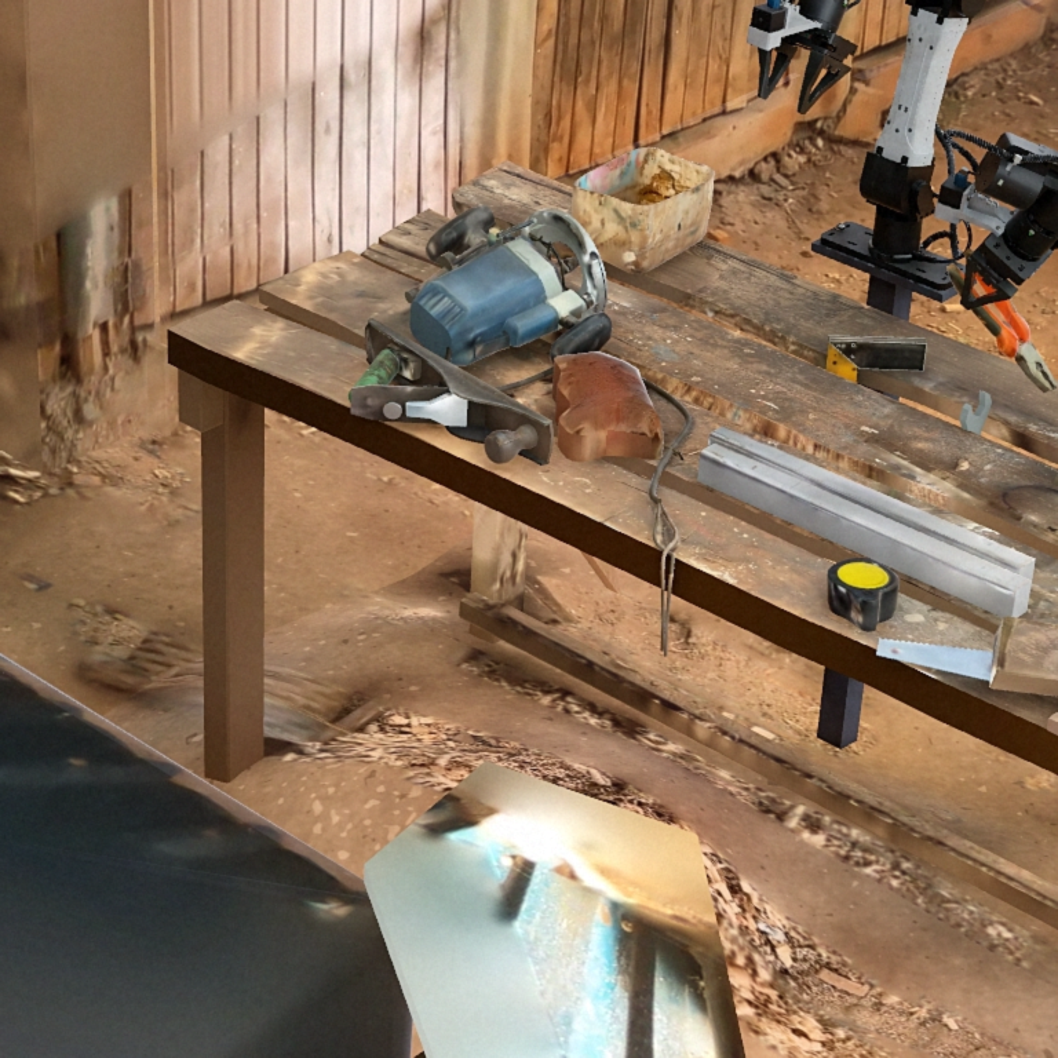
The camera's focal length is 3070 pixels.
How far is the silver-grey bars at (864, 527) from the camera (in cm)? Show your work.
Physical span ≈ 4.8 cm
Endpoints: (855, 550), (872, 511)
Span in pixels = √((872 − 855)² + (550 − 511)²) = 43 px
Depth = focal length × physical span / span in pixels = 3070 × 4.8 / 43 = 342.7 cm
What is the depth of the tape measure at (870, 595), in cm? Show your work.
Physical span ≈ 7.6 cm
Endpoints: (826, 595), (897, 595)
Span in pixels = 897 − 826 = 71 px
Depth = focal length × physical span / span in pixels = 3070 × 7.6 / 71 = 328.6 cm
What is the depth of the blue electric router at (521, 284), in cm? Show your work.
Physical span ≈ 23.6 cm
Endpoints: (416, 286), (607, 283)
Span in pixels = √((607 − 416)² + (286 − 283)²) = 191 px
Depth = focal length × physical span / span in pixels = 3070 × 23.6 / 191 = 379.3 cm
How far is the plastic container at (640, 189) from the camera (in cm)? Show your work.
Physical span ≈ 15.8 cm
Endpoints: (620, 155), (677, 253)
Span in pixels = √((677 − 620)² + (253 − 155)²) = 113 px
Depth = focal length × physical span / span in pixels = 3070 × 15.8 / 113 = 429.3 cm
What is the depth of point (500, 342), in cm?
372.5
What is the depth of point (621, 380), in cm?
360.5
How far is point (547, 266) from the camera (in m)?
3.747
